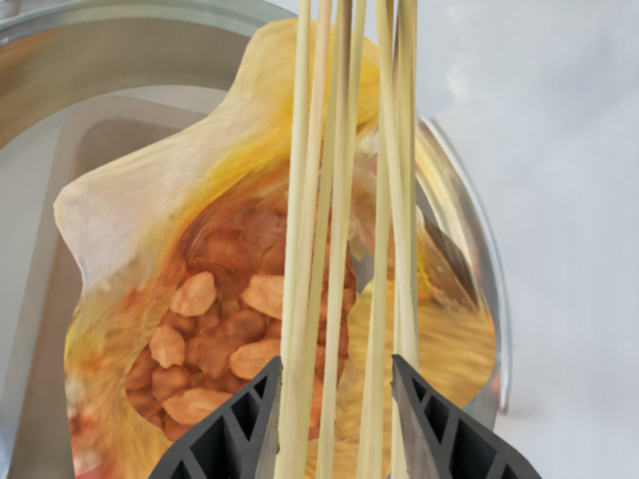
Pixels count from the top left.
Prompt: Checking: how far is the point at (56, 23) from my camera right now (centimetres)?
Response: Maybe 30.3 cm.

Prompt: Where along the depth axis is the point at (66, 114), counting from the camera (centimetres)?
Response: It's about 36.9 cm away.

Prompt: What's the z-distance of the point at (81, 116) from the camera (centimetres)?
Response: It's about 29.8 cm away.

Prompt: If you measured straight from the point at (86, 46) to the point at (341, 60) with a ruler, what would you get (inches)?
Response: It comes to 9.9 in.

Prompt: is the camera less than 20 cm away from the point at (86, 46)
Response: no

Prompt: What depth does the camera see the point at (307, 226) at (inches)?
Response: Maybe 5.1 in.

